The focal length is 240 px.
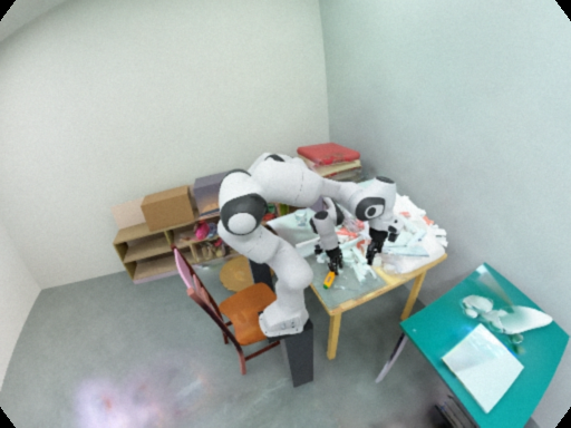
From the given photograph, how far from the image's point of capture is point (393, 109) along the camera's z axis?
5.246 ft

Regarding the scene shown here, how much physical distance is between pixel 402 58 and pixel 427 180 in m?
0.912

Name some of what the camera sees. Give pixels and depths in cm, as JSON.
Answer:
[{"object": "white square slab", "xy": [472, 359], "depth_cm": 62.5}, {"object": "wooden chair", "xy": [263, 295], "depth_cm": 154.5}, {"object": "carton", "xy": [177, 202], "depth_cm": 208.5}, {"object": "red quilt", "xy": [332, 156], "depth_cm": 180.3}]

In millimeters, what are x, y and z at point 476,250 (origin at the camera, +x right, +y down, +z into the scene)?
(1227, 233, 1165)

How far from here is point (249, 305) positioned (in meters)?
1.475

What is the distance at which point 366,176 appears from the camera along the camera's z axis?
2202 mm

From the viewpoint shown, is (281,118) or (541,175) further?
(281,118)

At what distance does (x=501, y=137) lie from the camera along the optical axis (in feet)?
2.780

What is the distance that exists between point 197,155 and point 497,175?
248.8 centimetres

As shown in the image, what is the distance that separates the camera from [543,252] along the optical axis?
27.37 inches

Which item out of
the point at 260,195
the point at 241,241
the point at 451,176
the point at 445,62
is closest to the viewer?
the point at 260,195

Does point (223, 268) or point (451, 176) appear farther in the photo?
point (223, 268)

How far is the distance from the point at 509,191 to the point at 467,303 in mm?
653

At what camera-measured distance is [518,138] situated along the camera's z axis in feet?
2.457

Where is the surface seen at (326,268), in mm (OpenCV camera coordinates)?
(228, 302, 1291)

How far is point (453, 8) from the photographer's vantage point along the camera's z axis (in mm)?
751

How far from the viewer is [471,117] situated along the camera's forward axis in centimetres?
99.6

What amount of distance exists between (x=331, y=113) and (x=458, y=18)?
176.8 cm
